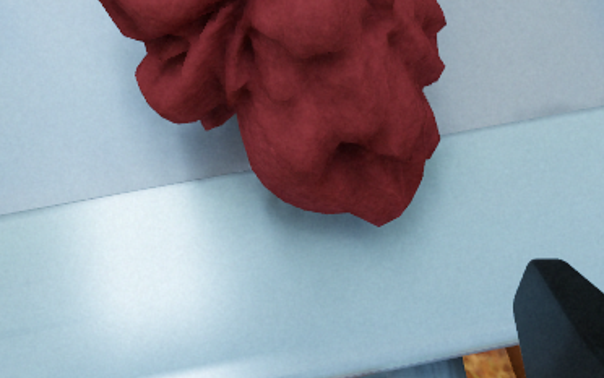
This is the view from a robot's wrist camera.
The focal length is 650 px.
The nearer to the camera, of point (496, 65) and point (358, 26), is point (358, 26).
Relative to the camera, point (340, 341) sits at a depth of 21 centimetres.
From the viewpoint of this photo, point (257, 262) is 21 centimetres away.
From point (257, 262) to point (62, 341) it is 7 centimetres.
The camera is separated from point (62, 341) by 20 centimetres.
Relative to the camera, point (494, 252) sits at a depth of 22 centimetres.
